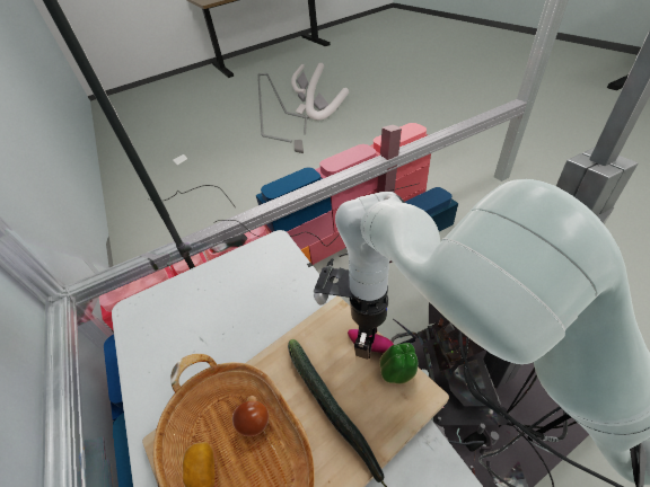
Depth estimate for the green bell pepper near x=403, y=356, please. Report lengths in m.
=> 0.729 m
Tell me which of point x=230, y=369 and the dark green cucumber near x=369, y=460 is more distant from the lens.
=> point x=230, y=369
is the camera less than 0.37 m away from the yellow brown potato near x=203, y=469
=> no
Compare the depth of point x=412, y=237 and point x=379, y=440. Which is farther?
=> point x=379, y=440
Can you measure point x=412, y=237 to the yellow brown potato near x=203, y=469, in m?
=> 0.597 m
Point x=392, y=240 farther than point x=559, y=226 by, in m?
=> 0.146 m
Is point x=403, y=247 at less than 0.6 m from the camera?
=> yes
